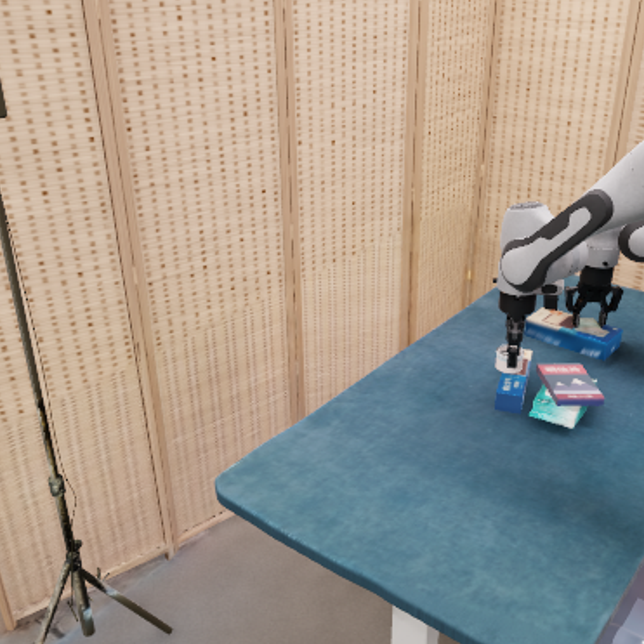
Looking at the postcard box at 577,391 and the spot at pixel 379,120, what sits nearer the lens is the postcard box at 577,391.
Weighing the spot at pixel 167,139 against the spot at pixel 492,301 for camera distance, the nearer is the spot at pixel 167,139.
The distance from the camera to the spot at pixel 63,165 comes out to 1.65 meters.
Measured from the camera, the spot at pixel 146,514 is 2.12 meters away.
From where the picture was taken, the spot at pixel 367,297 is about 2.46 meters away.
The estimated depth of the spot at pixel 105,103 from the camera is 1.65 meters.
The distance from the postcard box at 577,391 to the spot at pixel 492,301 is 0.60 meters.
